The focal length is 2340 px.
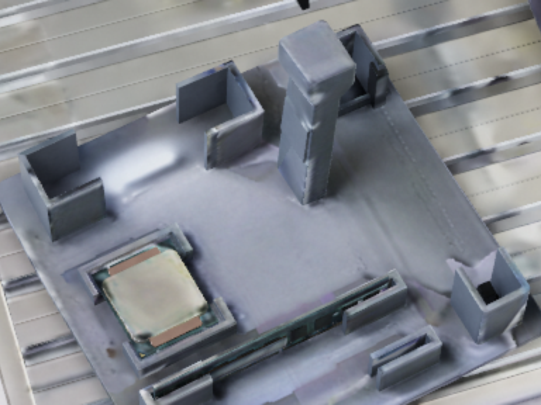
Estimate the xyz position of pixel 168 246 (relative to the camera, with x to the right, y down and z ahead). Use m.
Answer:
(-0.053, 0.023, 1.209)

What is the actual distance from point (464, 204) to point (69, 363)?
8.81 inches

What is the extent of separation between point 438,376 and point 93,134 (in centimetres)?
23.4

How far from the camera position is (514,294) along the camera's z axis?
1.166m

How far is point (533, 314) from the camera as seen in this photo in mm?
1204

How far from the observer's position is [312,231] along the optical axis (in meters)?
1.225

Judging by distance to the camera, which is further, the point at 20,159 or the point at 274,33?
the point at 274,33

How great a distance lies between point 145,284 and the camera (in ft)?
3.921

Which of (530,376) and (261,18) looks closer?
(530,376)

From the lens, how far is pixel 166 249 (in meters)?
1.208

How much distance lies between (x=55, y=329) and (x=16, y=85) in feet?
0.500

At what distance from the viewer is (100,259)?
3.948ft

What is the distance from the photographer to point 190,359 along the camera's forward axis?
3.903 feet

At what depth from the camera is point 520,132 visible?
126.1 centimetres

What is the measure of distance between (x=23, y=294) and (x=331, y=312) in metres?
0.163

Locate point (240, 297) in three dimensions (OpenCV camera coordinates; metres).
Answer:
(-0.016, 0.049, 1.206)

